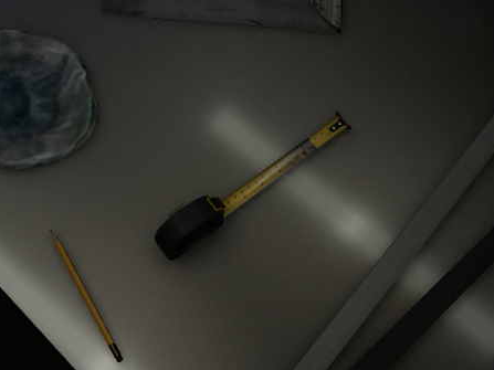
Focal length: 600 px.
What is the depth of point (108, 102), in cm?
71.5
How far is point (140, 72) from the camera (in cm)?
72.9
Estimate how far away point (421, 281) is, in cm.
67.9
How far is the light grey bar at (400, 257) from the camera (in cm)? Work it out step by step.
Physical size ≈ 2.8 cm
Endpoints: (388, 247), (408, 263)
Size in the image = √((408 - 388)² + (263 - 247)²) = 26 px
Depth = focal length · physical size / size in the image = 600 · 2.8 / 26 = 64.6 cm
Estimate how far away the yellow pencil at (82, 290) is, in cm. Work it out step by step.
Physical size ≈ 16.2 cm
Endpoints: (50, 229), (120, 360)
Size in the image = √((120 - 50)² + (360 - 229)²) = 149 px
Depth = focal length · physical size / size in the image = 600 · 16.2 / 149 = 65.2 cm
